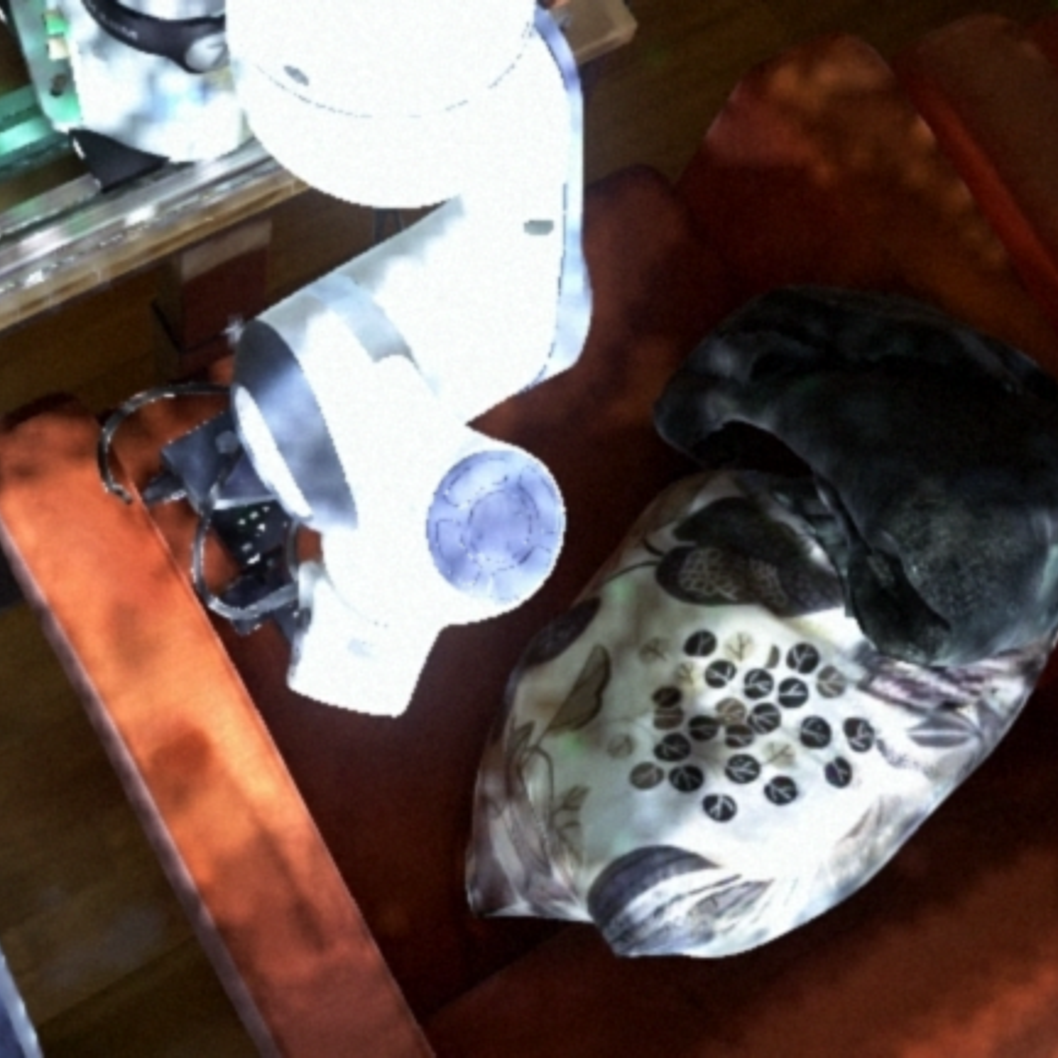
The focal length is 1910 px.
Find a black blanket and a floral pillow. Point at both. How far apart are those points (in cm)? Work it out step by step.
Black blanket: at (858, 388), depth ≈ 115.4 cm
Floral pillow: at (657, 770), depth ≈ 113.1 cm
Difference in the image plane ≈ 26.0 cm
Depth difference = 115.4 - 113.1 = 2.3 cm
Distance = √(difference in the image plane² + depth difference²) = √(26.0² + 2.3²) = 26.1 cm
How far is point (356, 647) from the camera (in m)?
0.98
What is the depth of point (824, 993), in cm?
110.7
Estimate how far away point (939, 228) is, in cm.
140.3
